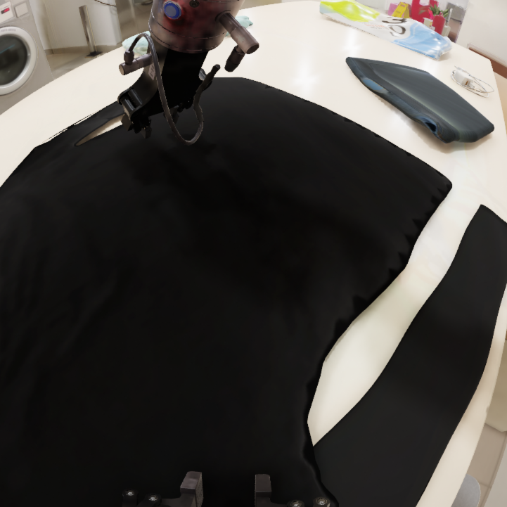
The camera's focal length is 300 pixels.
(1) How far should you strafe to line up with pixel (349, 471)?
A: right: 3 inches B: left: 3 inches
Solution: A
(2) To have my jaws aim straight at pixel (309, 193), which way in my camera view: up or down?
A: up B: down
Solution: A
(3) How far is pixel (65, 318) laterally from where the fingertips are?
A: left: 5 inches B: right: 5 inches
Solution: A
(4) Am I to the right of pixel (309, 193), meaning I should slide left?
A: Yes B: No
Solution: B
